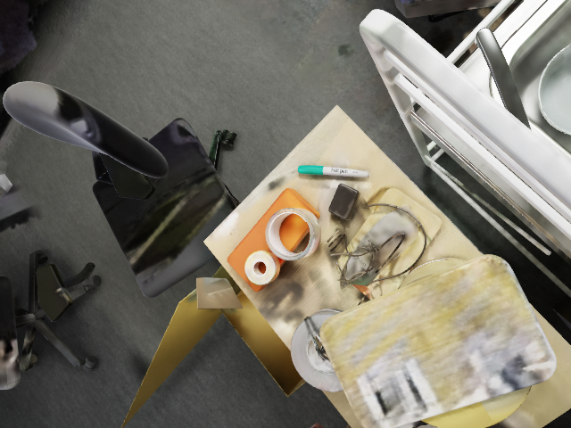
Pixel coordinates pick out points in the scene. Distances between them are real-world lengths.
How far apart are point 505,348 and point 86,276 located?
4.905 feet

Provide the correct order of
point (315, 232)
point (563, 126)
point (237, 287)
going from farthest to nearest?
point (237, 287)
point (563, 126)
point (315, 232)

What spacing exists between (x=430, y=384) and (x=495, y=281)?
144 mm

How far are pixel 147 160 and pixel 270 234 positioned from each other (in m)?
0.460

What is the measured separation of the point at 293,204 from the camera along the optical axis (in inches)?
34.12

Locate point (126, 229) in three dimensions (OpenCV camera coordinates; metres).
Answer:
(-0.559, 0.055, 1.590)

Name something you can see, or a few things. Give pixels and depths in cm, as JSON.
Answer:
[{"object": "wooden board", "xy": [477, 304], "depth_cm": 51.6}, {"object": "small tape roll", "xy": [251, 262], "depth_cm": 86.9}, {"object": "flat rounded rectangular slab", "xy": [376, 231], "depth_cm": 83.0}, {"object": "black chair", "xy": [166, 203], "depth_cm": 153.1}, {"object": "black power adapter", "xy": [340, 201], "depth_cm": 83.9}, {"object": "faucet", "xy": [498, 70], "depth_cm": 65.7}]

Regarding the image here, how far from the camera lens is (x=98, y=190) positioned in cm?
162.9

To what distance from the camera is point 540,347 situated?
19.50 inches

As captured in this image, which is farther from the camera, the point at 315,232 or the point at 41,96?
the point at 41,96

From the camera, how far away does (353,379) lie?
56.5 cm

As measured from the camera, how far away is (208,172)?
1.483 meters

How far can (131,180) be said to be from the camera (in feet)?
4.426

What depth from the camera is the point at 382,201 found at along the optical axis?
32.64 inches

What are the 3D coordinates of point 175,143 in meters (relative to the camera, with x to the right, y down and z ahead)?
(-0.369, -0.238, 1.517)

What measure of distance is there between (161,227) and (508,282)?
1.234m

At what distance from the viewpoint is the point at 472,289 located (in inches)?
20.39

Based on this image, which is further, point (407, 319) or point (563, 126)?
point (563, 126)
